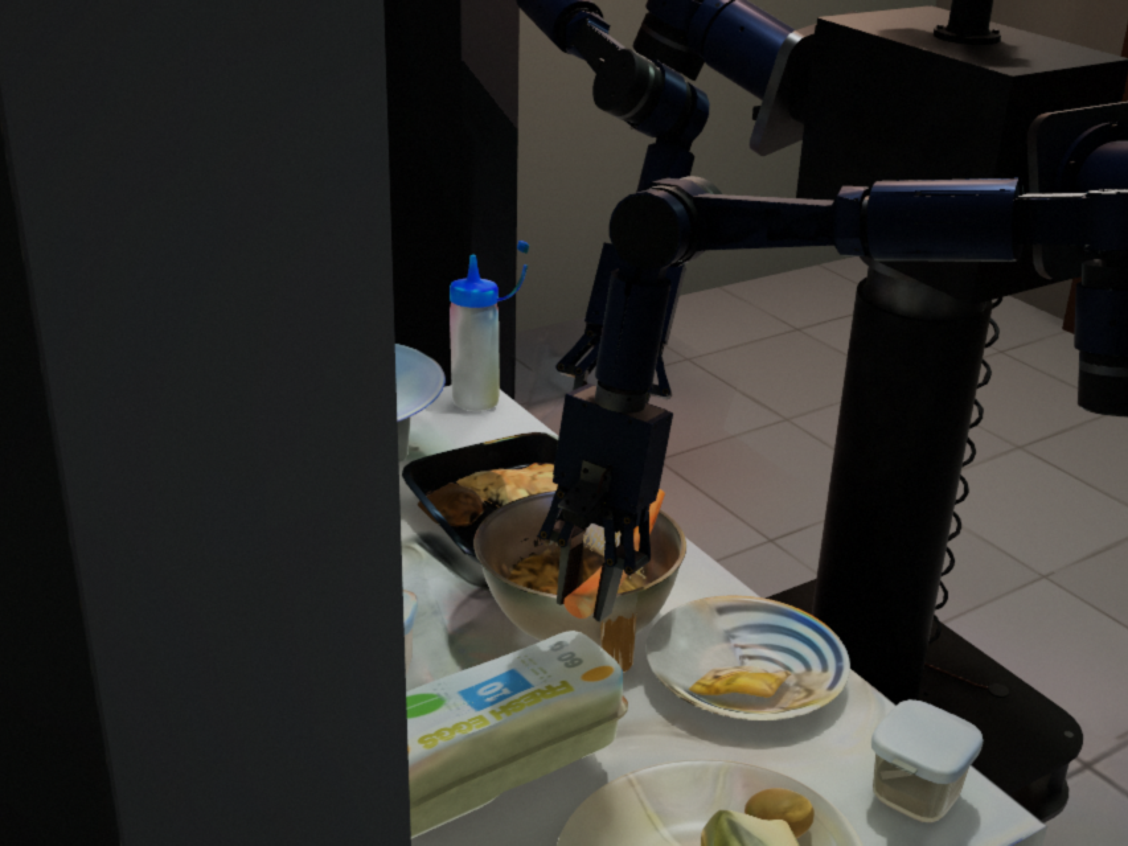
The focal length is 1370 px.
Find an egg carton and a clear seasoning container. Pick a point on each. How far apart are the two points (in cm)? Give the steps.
Egg carton: pixel (571, 680), depth ≈ 116.5 cm
Clear seasoning container: pixel (935, 777), depth ≈ 115.2 cm
Difference in the image plane ≈ 31.6 cm
Depth difference = 116.5 − 115.2 = 1.3 cm
Straight-line distance = √(difference in the image plane² + depth difference²) = √(31.6² + 1.3²) = 31.6 cm
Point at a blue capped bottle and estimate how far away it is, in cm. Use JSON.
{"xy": [484, 372], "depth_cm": 180.7}
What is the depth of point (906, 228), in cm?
99.9
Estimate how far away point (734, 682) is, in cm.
130.2
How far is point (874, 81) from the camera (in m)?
1.49
